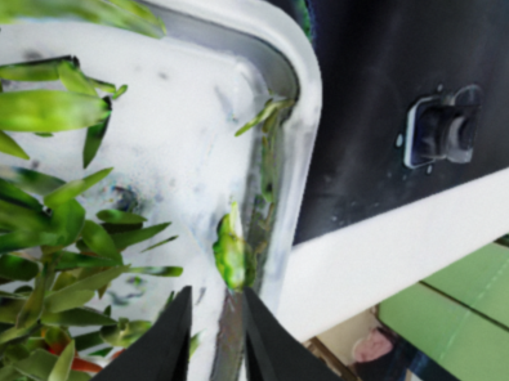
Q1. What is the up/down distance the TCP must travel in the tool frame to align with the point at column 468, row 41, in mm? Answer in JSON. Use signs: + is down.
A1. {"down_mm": -112}

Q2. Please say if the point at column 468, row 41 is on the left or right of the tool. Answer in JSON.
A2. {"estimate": "right"}

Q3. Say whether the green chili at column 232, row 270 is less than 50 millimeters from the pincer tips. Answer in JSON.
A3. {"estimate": true}

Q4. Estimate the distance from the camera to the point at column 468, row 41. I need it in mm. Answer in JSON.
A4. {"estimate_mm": 197}

